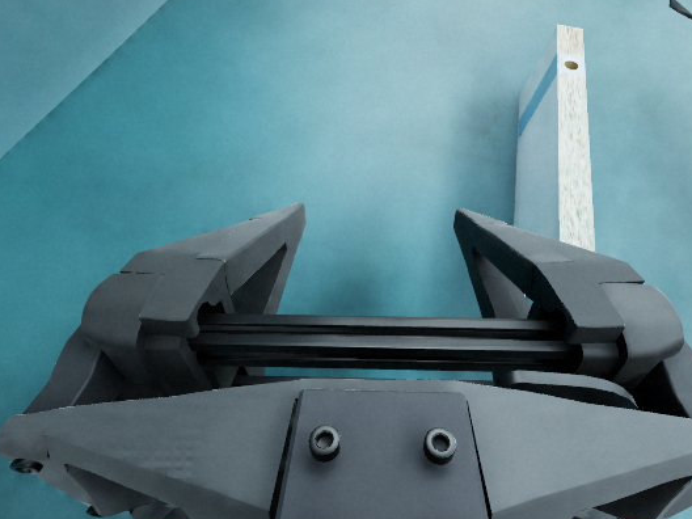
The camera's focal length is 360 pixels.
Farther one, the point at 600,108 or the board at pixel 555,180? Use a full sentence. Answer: Of the point at 600,108 and the board at pixel 555,180, the one farther from the camera is the point at 600,108.
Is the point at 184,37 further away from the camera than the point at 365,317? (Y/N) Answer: Y.
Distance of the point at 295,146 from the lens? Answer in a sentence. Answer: The distance between the camera and the point at 295,146 comes out to 0.24 meters.
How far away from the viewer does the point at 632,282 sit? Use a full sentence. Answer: The point at 632,282 has a depth from the camera of 0.08 meters.
